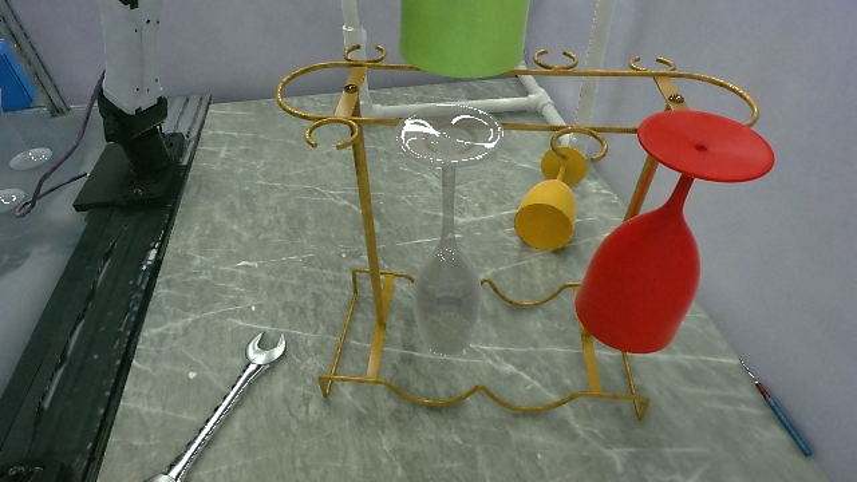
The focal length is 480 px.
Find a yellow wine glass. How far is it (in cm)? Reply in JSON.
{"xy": [540, 217], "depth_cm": 74.5}
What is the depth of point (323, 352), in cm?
57.9
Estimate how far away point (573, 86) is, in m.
0.923
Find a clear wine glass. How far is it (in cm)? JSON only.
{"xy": [442, 288], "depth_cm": 36.8}
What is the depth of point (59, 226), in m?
0.743
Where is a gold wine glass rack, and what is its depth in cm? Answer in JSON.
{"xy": [343, 109], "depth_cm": 33.1}
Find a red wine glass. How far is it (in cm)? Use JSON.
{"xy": [664, 279], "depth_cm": 33.1}
